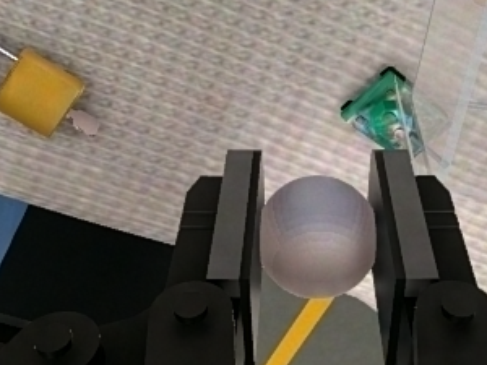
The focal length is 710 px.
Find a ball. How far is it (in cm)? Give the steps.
Position in the image: (310, 223)
Endpoints: (318, 175), (318, 300)
Size in pixels = 300 - 175 = 125 px
Actual size ≈ 2.3 cm
Depth = focal length × actual size / size in pixels = 710 × 2.3 / 125 = 13.1 cm
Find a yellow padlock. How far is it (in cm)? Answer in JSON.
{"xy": [44, 85], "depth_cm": 36.2}
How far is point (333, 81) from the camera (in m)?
0.375
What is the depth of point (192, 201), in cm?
13.0
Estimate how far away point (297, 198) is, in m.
0.130
